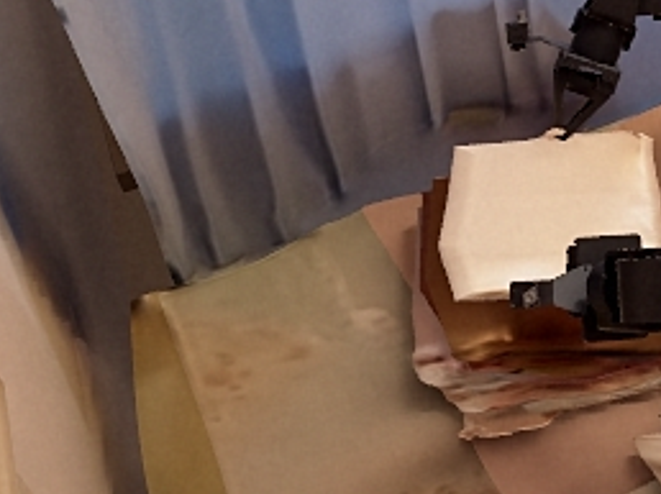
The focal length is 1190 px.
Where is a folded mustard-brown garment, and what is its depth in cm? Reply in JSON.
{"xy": [534, 367], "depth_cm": 133.4}
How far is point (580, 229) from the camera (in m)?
1.343
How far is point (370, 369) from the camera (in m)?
1.459
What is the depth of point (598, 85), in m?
1.344
